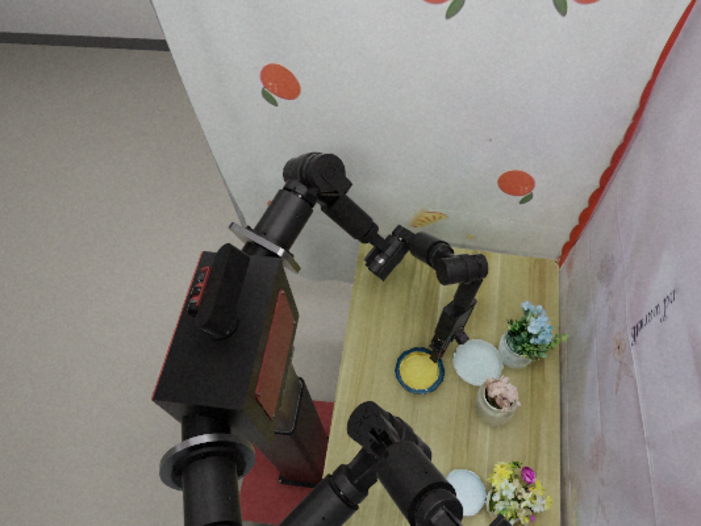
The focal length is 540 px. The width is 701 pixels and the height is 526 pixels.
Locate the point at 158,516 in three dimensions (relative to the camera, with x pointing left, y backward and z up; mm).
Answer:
(722, -2046, -953)

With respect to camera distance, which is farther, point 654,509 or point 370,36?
point 370,36

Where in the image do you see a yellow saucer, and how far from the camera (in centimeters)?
(410, 371), 150.0 centimeters

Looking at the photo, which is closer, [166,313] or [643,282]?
[643,282]

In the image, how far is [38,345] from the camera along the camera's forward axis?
2460 mm

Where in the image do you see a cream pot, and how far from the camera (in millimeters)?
(489,403), 1359 millimeters

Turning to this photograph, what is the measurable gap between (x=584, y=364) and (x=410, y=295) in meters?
0.532

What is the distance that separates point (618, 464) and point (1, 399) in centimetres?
239.9

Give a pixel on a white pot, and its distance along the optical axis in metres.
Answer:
[522,350], 1.371 metres

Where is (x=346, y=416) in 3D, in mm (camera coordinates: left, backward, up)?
(10, -1453, -414)

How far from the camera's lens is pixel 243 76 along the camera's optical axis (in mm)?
1274

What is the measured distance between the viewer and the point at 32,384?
2.362 metres

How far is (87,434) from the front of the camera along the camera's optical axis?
2230 mm

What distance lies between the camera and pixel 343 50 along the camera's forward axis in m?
1.151

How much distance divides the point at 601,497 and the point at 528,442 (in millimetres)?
284

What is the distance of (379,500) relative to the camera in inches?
52.63

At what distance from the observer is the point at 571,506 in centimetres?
126.9

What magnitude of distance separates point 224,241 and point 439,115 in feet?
5.567

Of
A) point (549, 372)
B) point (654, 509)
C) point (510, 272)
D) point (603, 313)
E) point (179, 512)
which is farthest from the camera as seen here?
point (179, 512)

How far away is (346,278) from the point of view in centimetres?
207.8
